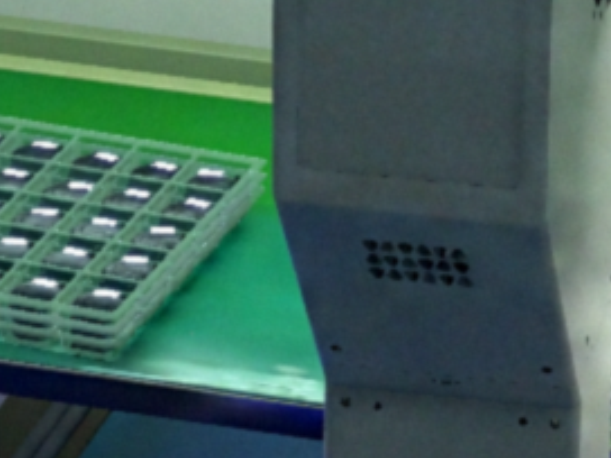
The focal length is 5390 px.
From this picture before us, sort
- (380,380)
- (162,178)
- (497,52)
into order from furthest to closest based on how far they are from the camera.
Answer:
(162,178) → (380,380) → (497,52)

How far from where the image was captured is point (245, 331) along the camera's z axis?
4.417 meters

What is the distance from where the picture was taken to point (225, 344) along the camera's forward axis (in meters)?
4.395

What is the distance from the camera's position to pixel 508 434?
12.480ft

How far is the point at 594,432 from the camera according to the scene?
386.6cm

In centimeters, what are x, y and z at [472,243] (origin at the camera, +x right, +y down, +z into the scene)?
(11.1, 1.0, 358.0)

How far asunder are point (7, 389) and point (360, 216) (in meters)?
0.859

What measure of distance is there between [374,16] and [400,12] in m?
0.019

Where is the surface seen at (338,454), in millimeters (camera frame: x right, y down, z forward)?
(23, 161, 3841)

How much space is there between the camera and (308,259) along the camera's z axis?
3.645 metres

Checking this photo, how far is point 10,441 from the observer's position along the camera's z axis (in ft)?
18.850

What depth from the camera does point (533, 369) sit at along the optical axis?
147.09 inches

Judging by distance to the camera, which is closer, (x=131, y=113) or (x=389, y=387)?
(x=389, y=387)

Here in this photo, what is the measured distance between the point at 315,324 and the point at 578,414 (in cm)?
20.4

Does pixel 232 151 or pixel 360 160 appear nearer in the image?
pixel 360 160

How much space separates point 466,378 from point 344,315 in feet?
0.364

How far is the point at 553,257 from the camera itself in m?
3.597
